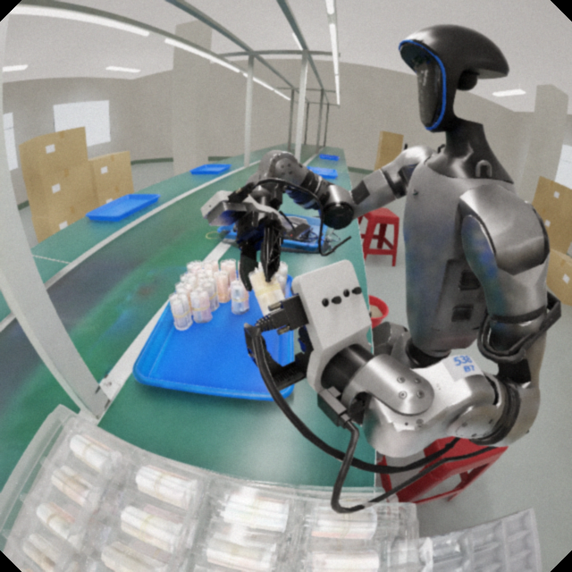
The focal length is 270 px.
Question: How far off is pixel (424, 228) from whoever took this picture?
(A) 62.5 centimetres (B) 29.4 centimetres
Answer: (B)

Question: How far off is pixel (113, 388) from whoever took this picture?
(A) 18.8 centimetres (B) 5.4 centimetres (C) 10.1 centimetres (D) 34.9 centimetres
Answer: (D)

Question: How far off is pixel (172, 287) from whoever took this picture?
(A) 19.1 centimetres (B) 60.1 centimetres (C) 28.0 centimetres (D) 41.0 centimetres
Answer: (B)

Question: How far off is pixel (214, 441) from whoever took this picture?
(A) 31.1 centimetres (B) 21.8 centimetres
Answer: (A)

Question: How far off is pixel (20, 222) from whoever took this picture?
(A) 16.4 centimetres (B) 10.2 centimetres
Answer: (A)

Question: How far off is pixel (434, 38) from whoever took this picture?
(A) 9.6 centimetres (B) 5.5 centimetres (C) 3.2 centimetres (D) 16.6 centimetres
Answer: (D)

Question: how far away is pixel (34, 362) from the camera in this shot
(A) 35.2 centimetres (B) 148.2 centimetres (C) 72.2 centimetres (D) 304.3 centimetres
Answer: (A)

Question: Estimate how far pixel (34, 362) lies from pixel (214, 441) in the physical scene.
(A) 26.4 centimetres (B) 41.0 centimetres
Answer: (B)

